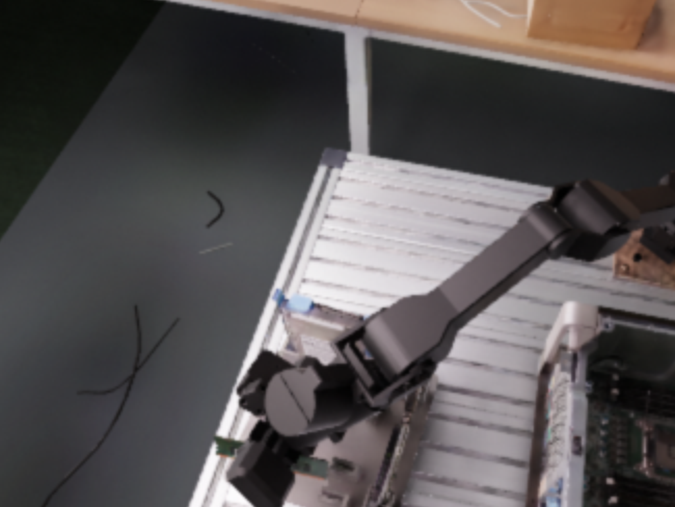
(1) is the camera less than 220cm away from pixel (474, 25)
Write 1 for yes and 0 for no.
Solution: 1
(2) I'm trying to figure out how much farther back pixel (385, 217) is than pixel (312, 481). Any idea? Use centimeters.
Solution: about 21.6cm
(3) Can you measure pixel (474, 25) to pixel (385, 217)? Use centimeters.
Solution: about 61.2cm
(4) How far is pixel (71, 123) from where the picture was taken? Use centimeters.
Solution: about 234.6cm
(5) Could you work out the distance between pixel (312, 481) and pixel (646, 296)? Use centimeters.
Solution: about 54.5cm
(6) How much distance separates the camera from pixel (646, 296)? Use centimeters.
Solution: about 89.3cm
(7) depth from camera for pixel (71, 472)
Use centimeters.
Solution: about 167.6cm
